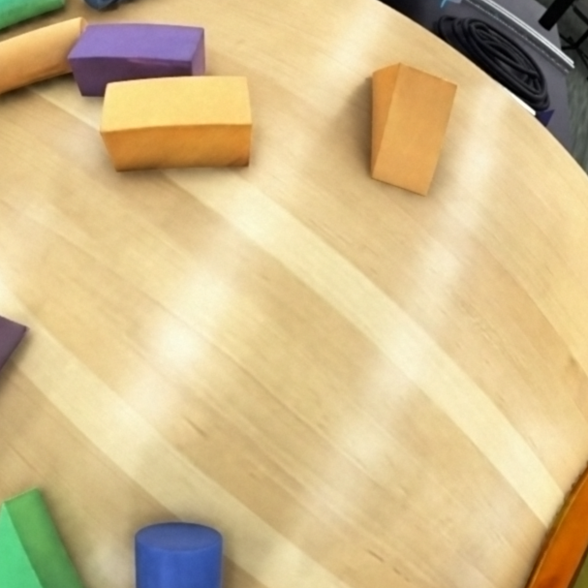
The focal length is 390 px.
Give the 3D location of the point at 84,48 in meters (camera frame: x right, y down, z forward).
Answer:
(-0.113, -0.156, 0.182)

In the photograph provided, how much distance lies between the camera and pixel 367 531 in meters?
0.175

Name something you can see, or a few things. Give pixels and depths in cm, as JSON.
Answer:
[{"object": "orange block", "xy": [156, 127], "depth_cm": 17.3}, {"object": "orange triangle", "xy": [415, 108], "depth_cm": 21.1}]

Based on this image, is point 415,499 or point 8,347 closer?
point 8,347

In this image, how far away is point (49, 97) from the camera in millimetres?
211

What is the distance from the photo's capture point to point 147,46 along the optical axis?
18.8cm

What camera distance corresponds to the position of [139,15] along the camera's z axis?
24.7cm

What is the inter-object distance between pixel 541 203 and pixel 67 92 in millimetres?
348

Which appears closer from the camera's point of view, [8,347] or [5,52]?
[8,347]

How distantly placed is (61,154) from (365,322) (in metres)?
0.202

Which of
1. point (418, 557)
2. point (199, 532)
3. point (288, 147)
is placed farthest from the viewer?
point (288, 147)

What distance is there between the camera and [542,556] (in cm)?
18.5

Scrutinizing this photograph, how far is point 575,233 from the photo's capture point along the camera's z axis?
268 mm

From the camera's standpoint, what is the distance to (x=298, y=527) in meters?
0.169

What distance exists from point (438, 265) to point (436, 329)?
0.126 feet

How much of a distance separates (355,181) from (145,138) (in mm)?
120

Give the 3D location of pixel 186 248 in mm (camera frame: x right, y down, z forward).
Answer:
(-54, -24, 197)

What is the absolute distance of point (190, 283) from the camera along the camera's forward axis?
0.192 metres
